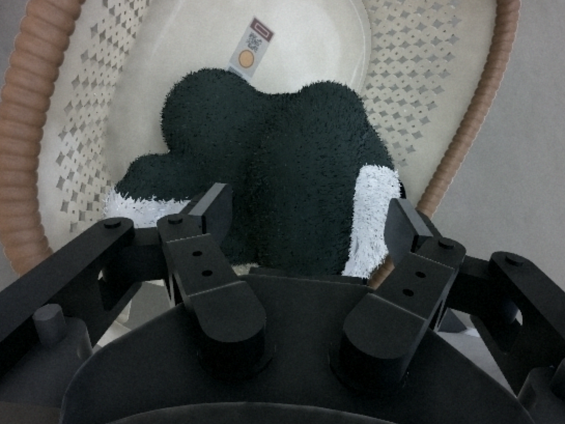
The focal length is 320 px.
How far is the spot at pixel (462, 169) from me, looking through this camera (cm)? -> 43.2 cm.
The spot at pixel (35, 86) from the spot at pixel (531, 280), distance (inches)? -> 6.5 in.
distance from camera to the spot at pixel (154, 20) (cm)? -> 20.5 cm.
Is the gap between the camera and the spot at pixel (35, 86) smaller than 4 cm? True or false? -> False.
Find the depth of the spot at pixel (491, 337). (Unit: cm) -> 9.4 cm.
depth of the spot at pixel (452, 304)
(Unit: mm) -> 103 mm.
